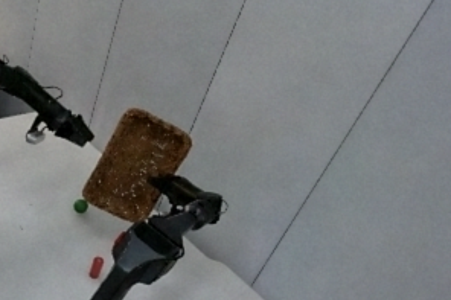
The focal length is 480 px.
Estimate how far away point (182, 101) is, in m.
1.449
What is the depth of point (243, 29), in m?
1.257
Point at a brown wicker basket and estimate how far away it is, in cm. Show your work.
Location: (118, 201)
Opposite edges: (112, 214), (162, 120)
Apparent size = √((162 − 112)² + (214 − 120)²) = 106 px
Physical size ≈ 29.2 cm
Distance from the camera = focal length × physical size / apparent size = 480 × 29.2 / 106 = 132.2 cm
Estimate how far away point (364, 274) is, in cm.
120.2
